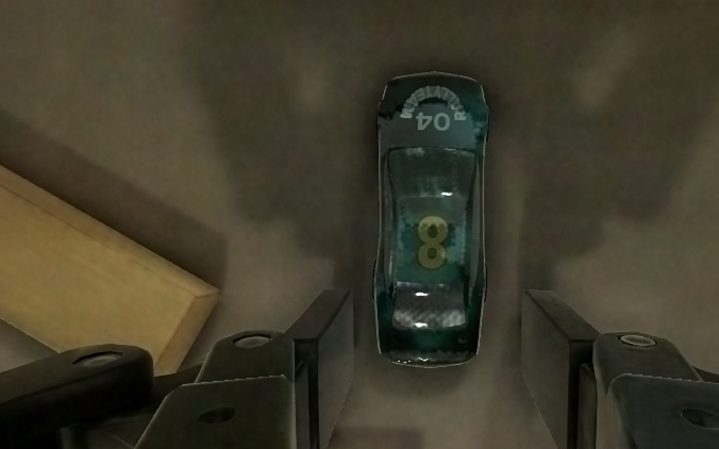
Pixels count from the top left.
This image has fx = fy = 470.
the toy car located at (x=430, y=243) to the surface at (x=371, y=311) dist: 3.0 cm.
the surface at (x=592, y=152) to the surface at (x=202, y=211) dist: 10.3 cm.
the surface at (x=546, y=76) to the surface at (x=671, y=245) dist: 5.5 cm.
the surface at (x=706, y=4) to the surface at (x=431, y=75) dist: 7.9 cm.
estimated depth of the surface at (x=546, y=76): 11.9 cm.
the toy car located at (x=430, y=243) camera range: 10.1 cm.
